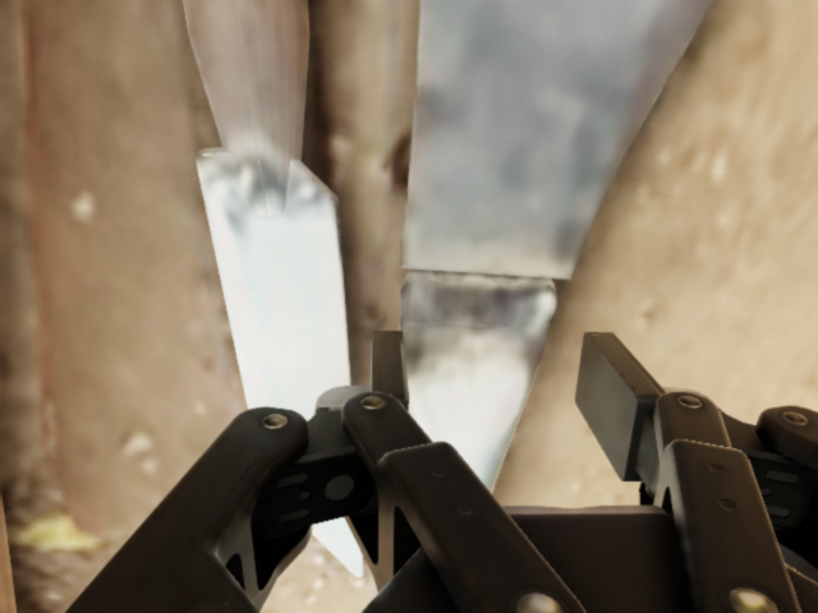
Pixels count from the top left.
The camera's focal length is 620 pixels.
### What movement along the gripper's own three axes takes its tips to the point at (160, 291)? Answer in cm.
Left 9.0 centimeters, up 1.8 centimeters, forward 0.9 centimeters.

### Looking at the image, is the point at (809, 207) situated on the gripper's left or right?
Right.

### the point at (59, 545) relative to the jaws, all three axes please
Answer in cm.
Left 14.9 centimeters, down 8.8 centimeters, forward 3.3 centimeters.

### Robot, how far forward along the approach axis is the point at (809, 207) from your fingertips? Answer in cm.
1.1 centimeters.

### To have my jaws aim straight at the point at (809, 207), which way in my camera view: up or down?
Up.

